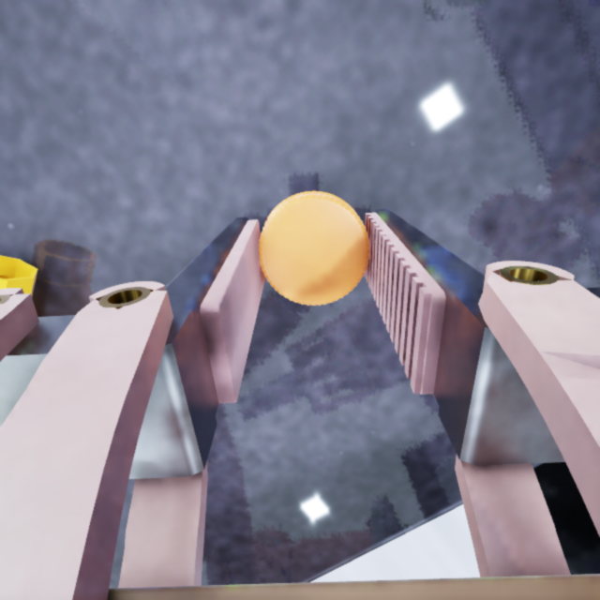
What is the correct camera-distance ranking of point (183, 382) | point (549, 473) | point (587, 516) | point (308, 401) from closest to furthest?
point (183, 382), point (308, 401), point (587, 516), point (549, 473)

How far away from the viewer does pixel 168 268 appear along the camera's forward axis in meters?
0.16

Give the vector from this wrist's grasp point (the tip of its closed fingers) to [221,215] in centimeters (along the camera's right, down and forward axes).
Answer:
(-3.8, -2.1, 4.8)

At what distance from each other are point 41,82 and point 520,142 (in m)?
0.19

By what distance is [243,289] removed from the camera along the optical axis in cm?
7.5

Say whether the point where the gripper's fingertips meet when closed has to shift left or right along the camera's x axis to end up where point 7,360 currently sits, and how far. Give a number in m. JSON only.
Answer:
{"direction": "left", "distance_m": 0.039}

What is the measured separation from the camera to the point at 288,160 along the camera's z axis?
0.15 meters

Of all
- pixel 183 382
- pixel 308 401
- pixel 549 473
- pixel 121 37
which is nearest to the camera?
pixel 183 382

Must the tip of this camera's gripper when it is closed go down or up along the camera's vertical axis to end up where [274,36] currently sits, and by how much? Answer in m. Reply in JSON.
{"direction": "up", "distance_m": 0.085}

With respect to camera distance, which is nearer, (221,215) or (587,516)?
(221,215)

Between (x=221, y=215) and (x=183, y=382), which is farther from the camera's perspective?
(x=221, y=215)

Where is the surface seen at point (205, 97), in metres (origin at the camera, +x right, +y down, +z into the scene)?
(-0.038, -0.081, 0.143)

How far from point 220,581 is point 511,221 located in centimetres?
25.4

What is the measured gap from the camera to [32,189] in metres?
0.15

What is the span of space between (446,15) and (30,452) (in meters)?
0.18

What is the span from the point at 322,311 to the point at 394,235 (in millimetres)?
89

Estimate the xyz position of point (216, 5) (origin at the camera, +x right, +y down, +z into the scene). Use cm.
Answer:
(-3.1, -11.1, 13.4)

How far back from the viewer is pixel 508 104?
143 mm

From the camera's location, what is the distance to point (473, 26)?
13.6cm

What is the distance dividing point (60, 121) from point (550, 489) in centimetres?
53.7

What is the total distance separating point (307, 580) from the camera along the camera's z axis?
0.21 m

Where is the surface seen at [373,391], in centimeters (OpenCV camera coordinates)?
(3.7, 4.6, 17.9)

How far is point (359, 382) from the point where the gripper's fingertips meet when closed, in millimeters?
93

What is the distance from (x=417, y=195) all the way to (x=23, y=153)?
6.54 inches

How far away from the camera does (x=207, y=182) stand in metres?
0.15

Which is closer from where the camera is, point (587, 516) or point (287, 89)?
point (287, 89)

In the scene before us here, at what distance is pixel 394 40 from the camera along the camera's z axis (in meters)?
0.14
